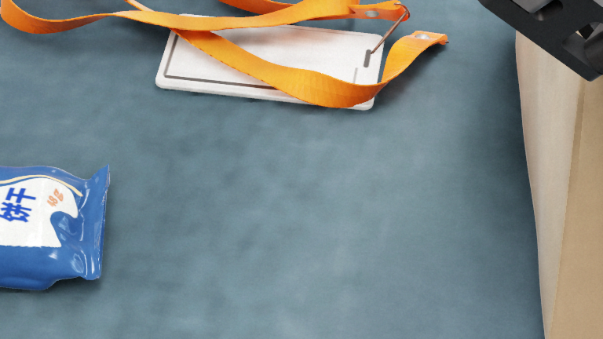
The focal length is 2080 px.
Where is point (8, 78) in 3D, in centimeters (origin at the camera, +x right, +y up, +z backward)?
(-13.2, 4.1, -93.3)

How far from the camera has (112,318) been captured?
813mm

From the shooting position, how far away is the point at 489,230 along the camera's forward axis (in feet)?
2.831

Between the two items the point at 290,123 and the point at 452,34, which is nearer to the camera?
the point at 290,123

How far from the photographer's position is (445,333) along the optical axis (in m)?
0.813

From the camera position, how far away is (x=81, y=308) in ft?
2.679

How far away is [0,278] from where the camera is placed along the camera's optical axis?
2.674 feet

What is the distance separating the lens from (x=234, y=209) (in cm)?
86.7

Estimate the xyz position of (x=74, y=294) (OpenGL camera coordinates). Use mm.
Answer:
(-90, -49, -822)

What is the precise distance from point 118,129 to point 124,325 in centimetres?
12.5

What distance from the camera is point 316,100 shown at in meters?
0.918

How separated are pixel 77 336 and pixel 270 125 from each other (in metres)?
0.156

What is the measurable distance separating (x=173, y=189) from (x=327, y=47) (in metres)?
0.122

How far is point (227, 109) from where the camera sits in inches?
36.27

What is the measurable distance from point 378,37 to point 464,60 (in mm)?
41

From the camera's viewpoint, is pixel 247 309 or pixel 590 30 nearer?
pixel 590 30
